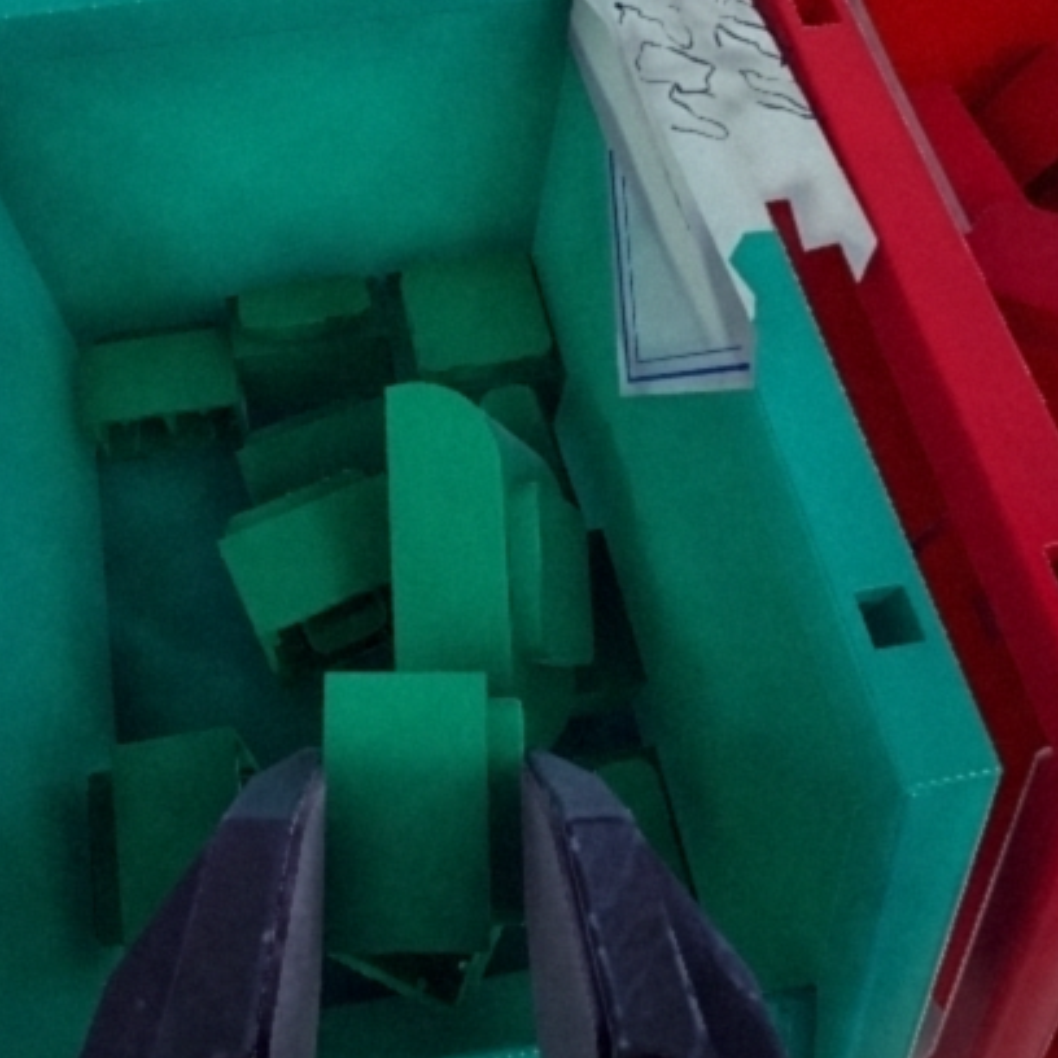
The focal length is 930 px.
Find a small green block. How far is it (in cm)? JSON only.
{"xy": [455, 792], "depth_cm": 10.4}
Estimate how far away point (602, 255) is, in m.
0.151
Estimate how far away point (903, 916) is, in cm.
10.1
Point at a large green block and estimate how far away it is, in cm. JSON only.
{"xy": [514, 582], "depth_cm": 13.5}
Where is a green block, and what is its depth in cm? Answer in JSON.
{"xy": [128, 387], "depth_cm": 18.4}
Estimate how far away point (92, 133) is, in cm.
14.9
